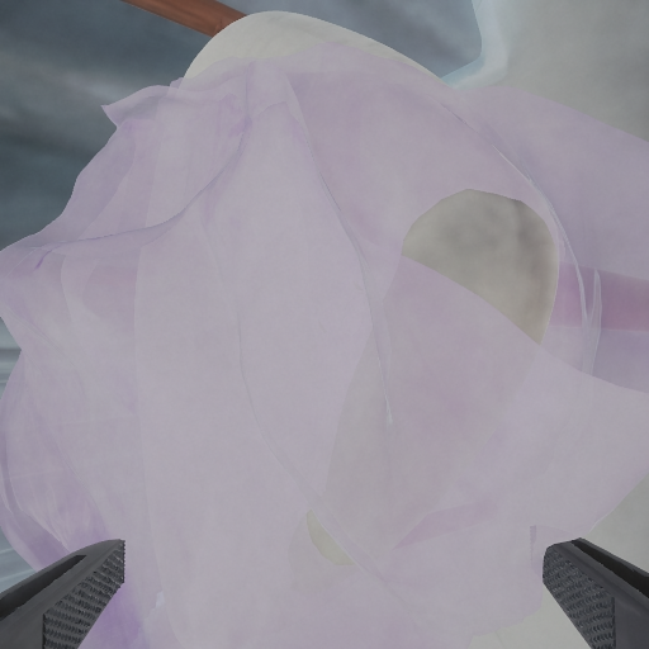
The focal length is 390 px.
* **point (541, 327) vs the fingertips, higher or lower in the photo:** Higher.
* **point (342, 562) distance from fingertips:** 7 centimetres.
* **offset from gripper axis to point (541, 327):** Right by 5 centimetres, up by 5 centimetres.
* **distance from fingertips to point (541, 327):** 8 centimetres.
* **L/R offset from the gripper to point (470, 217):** Right by 4 centimetres.
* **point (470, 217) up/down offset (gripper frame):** Up by 8 centimetres.
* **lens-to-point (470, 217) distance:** 9 centimetres.
